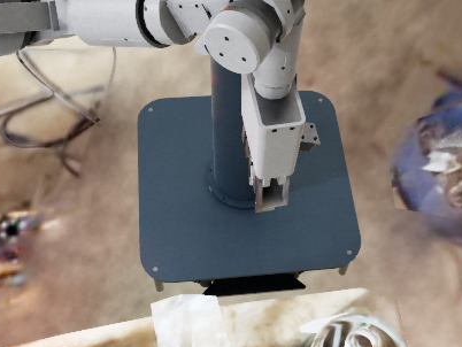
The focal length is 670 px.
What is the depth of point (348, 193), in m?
1.68
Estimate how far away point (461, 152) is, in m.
1.93
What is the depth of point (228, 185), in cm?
158.5
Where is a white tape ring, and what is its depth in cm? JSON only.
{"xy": [360, 331], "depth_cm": 90.0}
